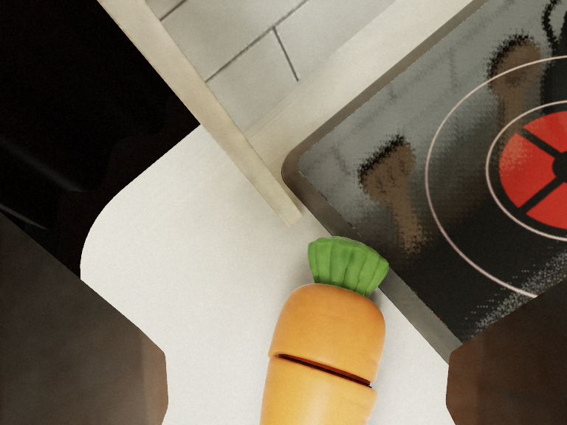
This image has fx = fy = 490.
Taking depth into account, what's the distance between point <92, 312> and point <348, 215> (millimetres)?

~155 mm

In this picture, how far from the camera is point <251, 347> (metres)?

~0.198 m

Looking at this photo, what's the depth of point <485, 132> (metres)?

~0.201 m

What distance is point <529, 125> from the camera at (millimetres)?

~195 mm

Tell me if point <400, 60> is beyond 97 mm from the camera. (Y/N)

Y

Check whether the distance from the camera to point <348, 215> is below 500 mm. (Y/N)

Y

